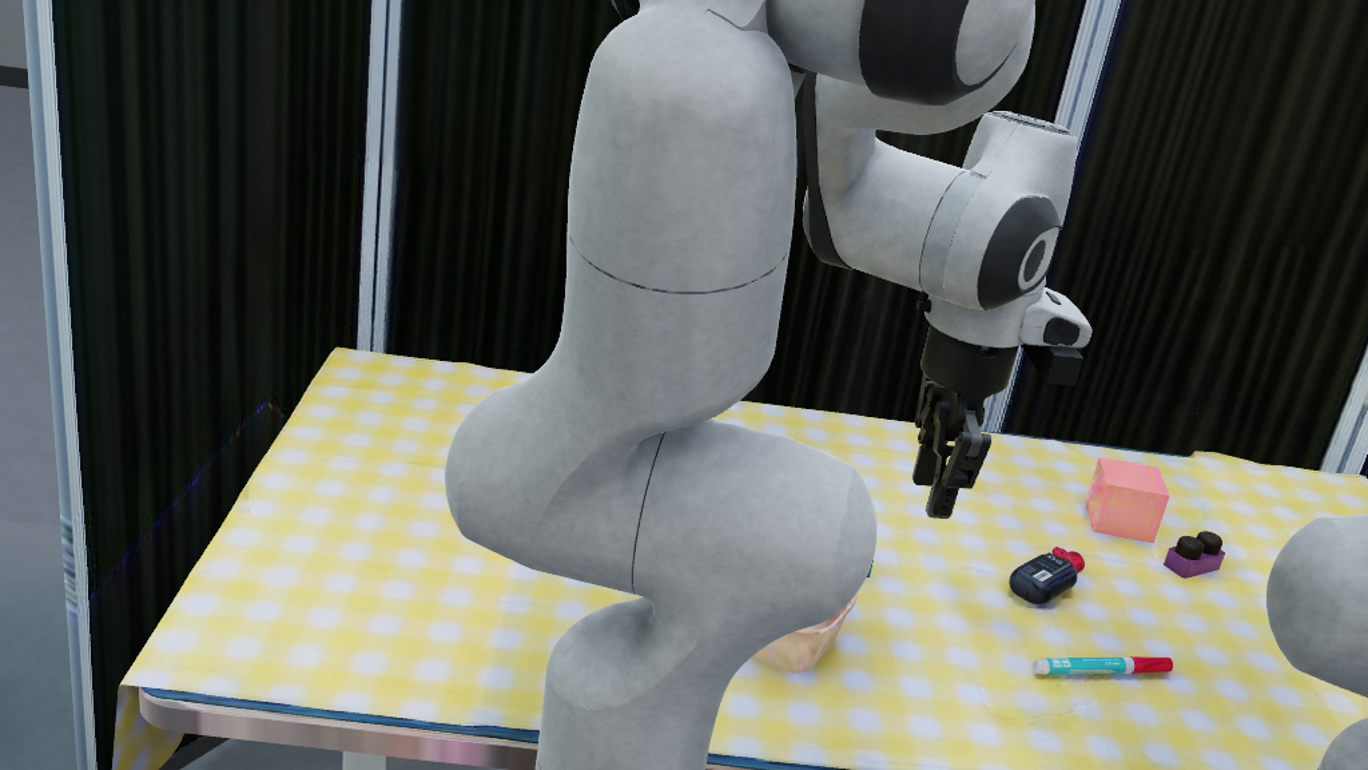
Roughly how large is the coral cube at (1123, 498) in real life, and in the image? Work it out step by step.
True size ≈ 9.7 cm
Edge pixels: (1087, 491), (1166, 507)
Size in the image = √((1166 - 1087)² + (507 - 491)²) = 81 px
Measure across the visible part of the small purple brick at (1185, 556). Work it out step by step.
True size ≈ 6.4 cm
Edge pixels: (1163, 562), (1220, 548)
Size in the image = √((1220 - 1163)² + (562 - 548)²) = 59 px
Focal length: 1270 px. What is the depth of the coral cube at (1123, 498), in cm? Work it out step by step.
Depth = focal length × true size / size in the image = 1270 × 9.7 / 81 = 152.1 cm
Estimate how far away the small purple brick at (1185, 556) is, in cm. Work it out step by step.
Depth = focal length × true size / size in the image = 1270 × 6.4 / 59 = 137.8 cm
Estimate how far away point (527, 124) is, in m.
1.84
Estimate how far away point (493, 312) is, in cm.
196.1
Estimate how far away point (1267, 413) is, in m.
1.87
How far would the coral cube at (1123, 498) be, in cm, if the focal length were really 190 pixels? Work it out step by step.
Depth = focal length × true size / size in the image = 190 × 9.7 / 81 = 22.8 cm
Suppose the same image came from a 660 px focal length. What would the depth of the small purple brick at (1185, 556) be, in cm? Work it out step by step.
Depth = focal length × true size / size in the image = 660 × 6.4 / 59 = 71.6 cm
